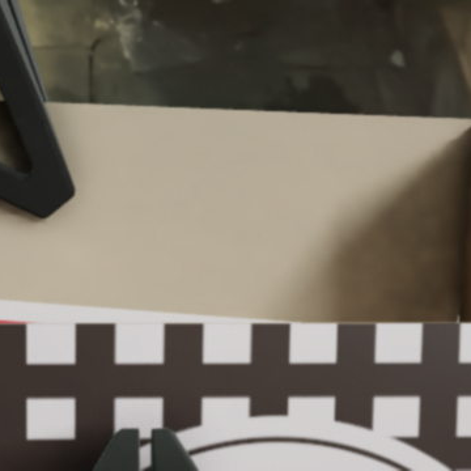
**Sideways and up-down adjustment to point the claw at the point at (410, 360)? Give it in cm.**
Just 4.1cm right and 1.0cm up.

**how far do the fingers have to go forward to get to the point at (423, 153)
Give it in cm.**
About 14.5cm.

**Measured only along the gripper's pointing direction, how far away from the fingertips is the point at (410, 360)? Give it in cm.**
About 1.1cm.

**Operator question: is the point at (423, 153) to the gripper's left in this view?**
no

